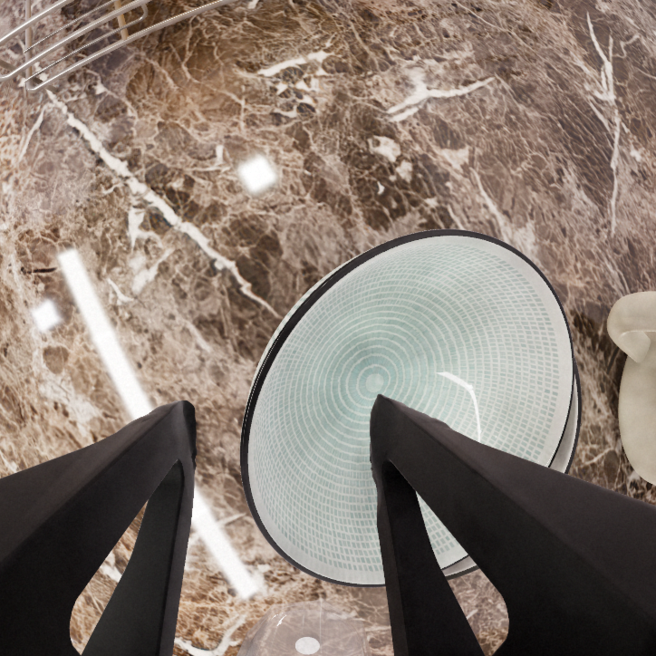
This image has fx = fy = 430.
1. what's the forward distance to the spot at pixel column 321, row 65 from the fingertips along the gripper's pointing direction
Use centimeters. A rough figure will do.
Depth-wise, along the approach, the spot at pixel column 321, row 65 lies in front of the fingers by 17 cm.
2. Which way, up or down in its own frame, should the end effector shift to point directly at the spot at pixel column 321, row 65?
In the end effector's frame, pointing straight at the spot at pixel column 321, row 65 requires the gripper to move up.
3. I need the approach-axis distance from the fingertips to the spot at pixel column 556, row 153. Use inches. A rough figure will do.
The along-axis distance from the fingertips to the spot at pixel column 556, row 153 works out to 5 in.
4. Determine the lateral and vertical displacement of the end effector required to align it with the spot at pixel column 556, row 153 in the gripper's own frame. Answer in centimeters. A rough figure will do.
The alignment correction needed for the spot at pixel column 556, row 153 in the end effector's frame is 15 cm right and 7 cm up.
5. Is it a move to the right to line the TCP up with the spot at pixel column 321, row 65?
yes
